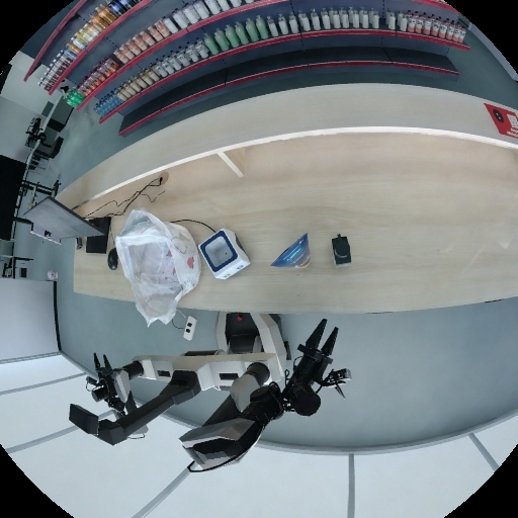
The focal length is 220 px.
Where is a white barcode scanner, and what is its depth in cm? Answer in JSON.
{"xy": [234, 258], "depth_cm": 57.5}
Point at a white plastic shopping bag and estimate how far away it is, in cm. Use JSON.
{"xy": [158, 262], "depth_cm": 73.0}
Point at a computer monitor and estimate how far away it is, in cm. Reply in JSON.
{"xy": [58, 211], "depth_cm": 54.5}
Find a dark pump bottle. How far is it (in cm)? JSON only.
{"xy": [342, 249], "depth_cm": 41.7}
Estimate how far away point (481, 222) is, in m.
0.41
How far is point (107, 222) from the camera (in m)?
0.85
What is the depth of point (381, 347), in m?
1.32
